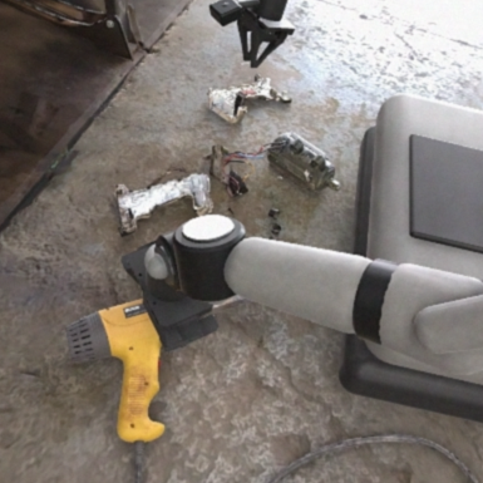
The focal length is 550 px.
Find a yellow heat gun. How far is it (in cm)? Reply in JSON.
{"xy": [136, 345], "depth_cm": 67.3}
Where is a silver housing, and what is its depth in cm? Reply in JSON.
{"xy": [158, 193], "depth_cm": 88.5}
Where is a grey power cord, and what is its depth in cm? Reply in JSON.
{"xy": [350, 443], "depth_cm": 67.2}
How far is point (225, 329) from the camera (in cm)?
75.6
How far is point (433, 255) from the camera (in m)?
0.650
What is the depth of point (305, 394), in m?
0.713
